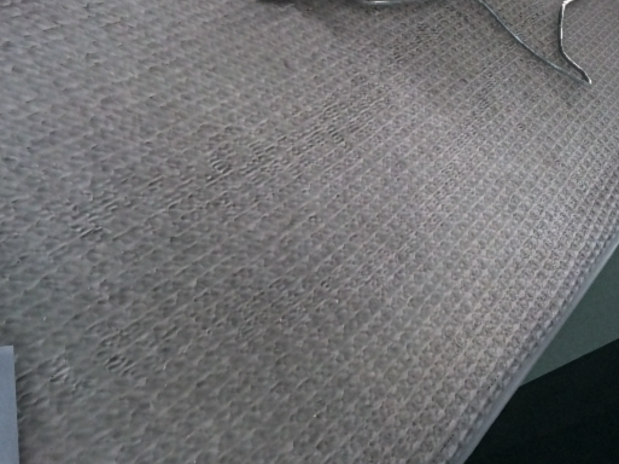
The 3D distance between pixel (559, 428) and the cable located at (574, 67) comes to 12.6 inches.
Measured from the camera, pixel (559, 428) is 22.3 inches away.
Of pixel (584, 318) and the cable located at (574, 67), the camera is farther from pixel (584, 318).
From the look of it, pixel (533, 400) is 26.9 inches from the camera.
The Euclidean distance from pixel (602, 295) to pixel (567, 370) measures 39.6 inches.
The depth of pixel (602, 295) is 62.0 inches.
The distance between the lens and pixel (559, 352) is 55.6 inches.
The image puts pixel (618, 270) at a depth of 65.1 inches.
